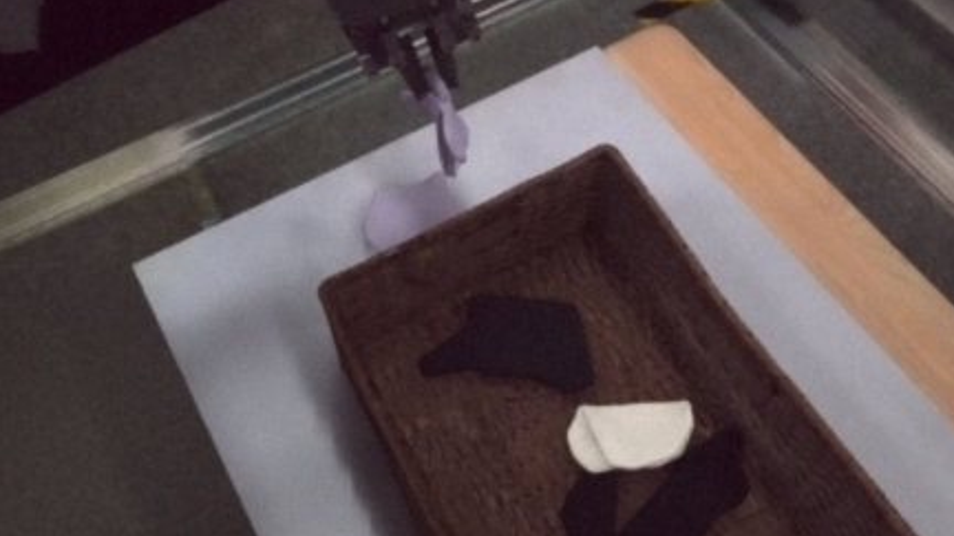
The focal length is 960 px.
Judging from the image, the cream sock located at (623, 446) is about 9 centimeters long.
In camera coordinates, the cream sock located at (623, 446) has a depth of 73 centimeters.
